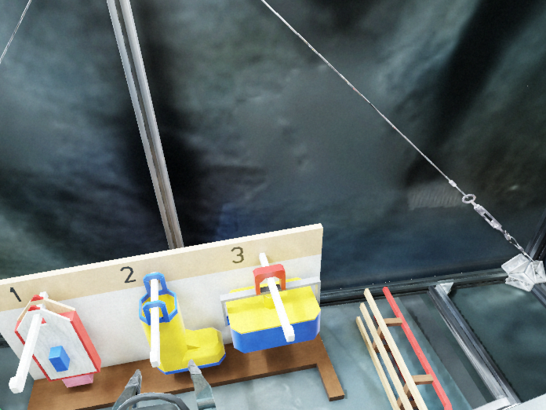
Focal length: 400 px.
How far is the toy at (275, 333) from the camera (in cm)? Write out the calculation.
Physical size ≈ 12.0 cm
Opposite edges: (233, 340), (319, 326)
Size in the image = √((319 - 233)² + (340 - 326)²) = 87 px
Depth = focal length × physical size / size in the image = 400 × 12.0 / 87 = 55.2 cm
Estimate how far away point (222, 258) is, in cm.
54.0
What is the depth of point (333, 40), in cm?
45.9
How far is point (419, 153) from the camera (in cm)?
55.9
